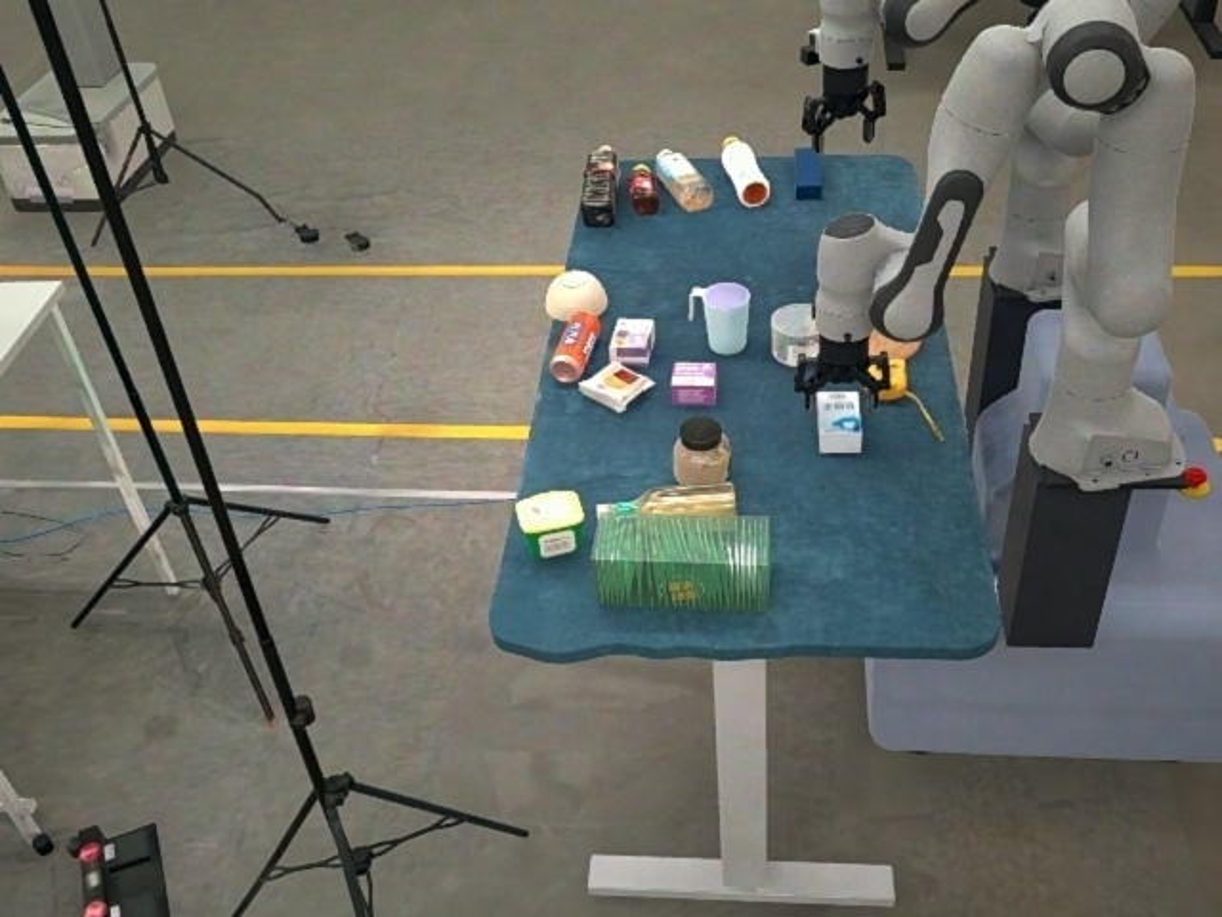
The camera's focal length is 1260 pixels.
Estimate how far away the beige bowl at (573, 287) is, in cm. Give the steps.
Real size ≈ 10.9 cm
Edges: (546, 296), (605, 296)
Apparent size = 605 - 546 = 59 px
Distance from the camera = focal length * real size / apparent size = 1260 * 10.9 / 59 = 232.8 cm
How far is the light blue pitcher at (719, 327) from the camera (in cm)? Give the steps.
Real size ≈ 12.3 cm
Edges: (719, 282), (719, 353)
Apparent size = 353 - 282 = 71 px
Distance from the camera = focal length * real size / apparent size = 1260 * 12.3 / 71 = 218.3 cm
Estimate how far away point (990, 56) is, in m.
1.547
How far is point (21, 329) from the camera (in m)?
2.416
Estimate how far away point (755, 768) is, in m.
2.072
